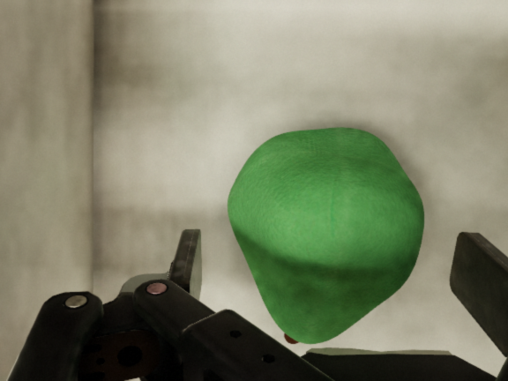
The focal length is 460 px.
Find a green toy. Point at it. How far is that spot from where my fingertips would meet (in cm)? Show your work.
Where the fingertips would meet: at (318, 239), depth ≈ 17.1 cm
Green toy: at (325, 212), depth ≈ 12.8 cm
Forward = object depth − fingertip depth = 12.8 − 17.1 = -4.3 cm
Right of the fingertips ≈ -0.7 cm
Down from the fingertips ≈ -1.2 cm
Total distance = √(forward² + right² + down²) = √((-4.3)² + (-0.7)² + (-1.2)²) = 4.5 cm
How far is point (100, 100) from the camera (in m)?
0.185
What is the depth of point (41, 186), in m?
0.139
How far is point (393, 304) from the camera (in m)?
0.212
